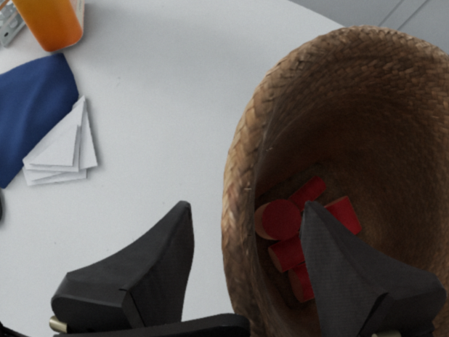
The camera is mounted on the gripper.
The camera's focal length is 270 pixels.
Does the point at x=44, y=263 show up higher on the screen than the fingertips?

No.

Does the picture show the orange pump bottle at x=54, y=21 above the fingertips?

Yes.

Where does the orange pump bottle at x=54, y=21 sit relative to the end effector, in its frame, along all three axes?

26.7cm to the left, 13.6cm up, 24.6cm forward.

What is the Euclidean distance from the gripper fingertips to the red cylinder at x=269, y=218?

About 18.0cm.

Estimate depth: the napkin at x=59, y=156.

About 29.1cm.

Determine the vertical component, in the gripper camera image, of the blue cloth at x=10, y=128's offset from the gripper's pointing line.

0.1cm up.

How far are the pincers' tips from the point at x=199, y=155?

About 24.3cm.

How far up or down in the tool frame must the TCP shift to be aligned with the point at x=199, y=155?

6.7cm down.

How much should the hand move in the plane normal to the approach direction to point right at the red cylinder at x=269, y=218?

2.4cm to the right, 10.7cm down.

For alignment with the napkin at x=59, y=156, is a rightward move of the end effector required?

No.

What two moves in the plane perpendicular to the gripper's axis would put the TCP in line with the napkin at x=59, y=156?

24.2cm to the left, 4.4cm down.

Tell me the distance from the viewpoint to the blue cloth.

About 27.3cm.

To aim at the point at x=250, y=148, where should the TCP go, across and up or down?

0.1cm to the right, 2.9cm up.

